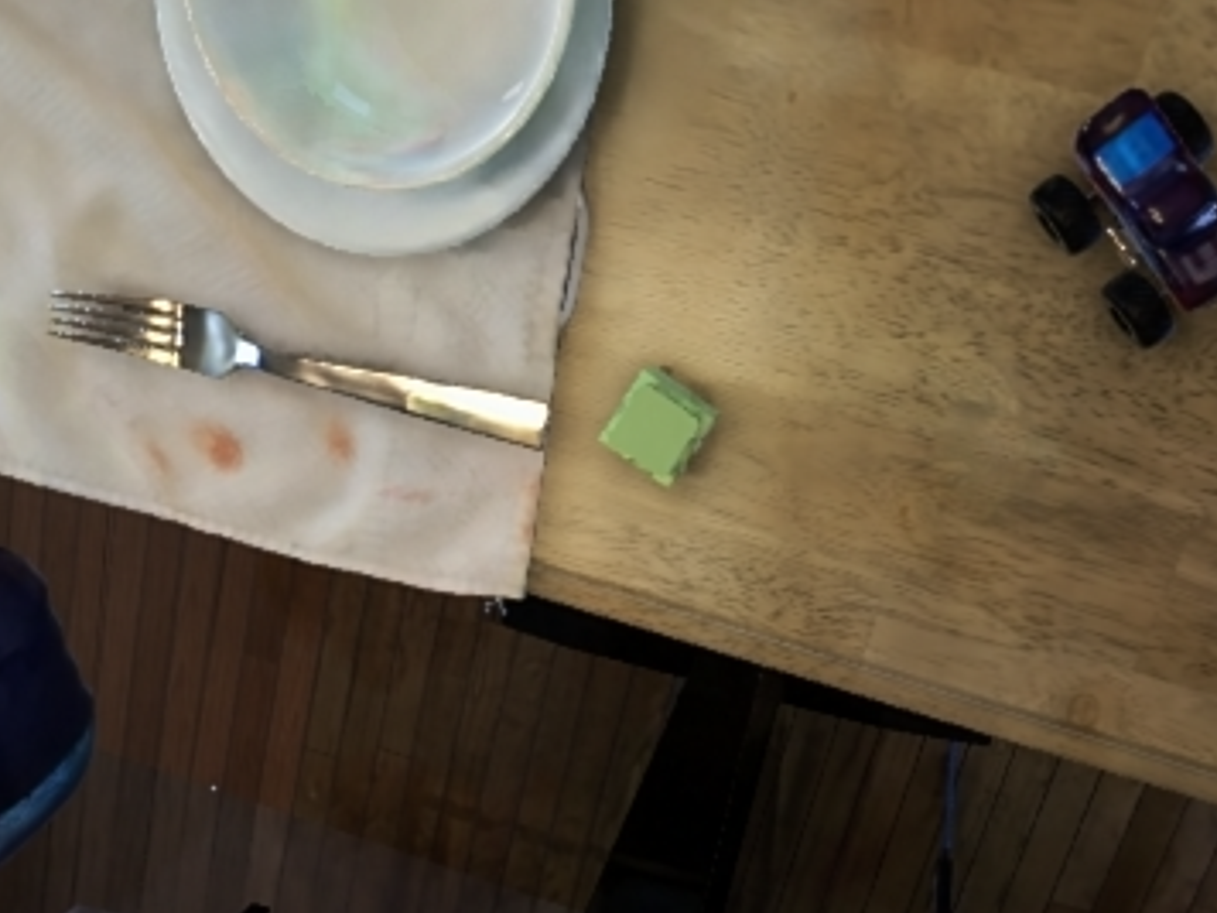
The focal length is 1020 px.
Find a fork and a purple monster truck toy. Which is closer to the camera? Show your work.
Fork: pixel (210, 329), depth ≈ 41.2 cm
Purple monster truck toy: pixel (1205, 244), depth ≈ 31.2 cm
Compare the depths: 31.2 < 41.2
Answer: purple monster truck toy
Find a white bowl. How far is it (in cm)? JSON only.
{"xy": [374, 11], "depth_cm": 37.0}
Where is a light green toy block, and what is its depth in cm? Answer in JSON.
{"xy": [637, 435], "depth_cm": 37.4}
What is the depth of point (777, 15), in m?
0.356
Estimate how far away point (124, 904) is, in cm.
165.1
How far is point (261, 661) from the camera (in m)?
1.503
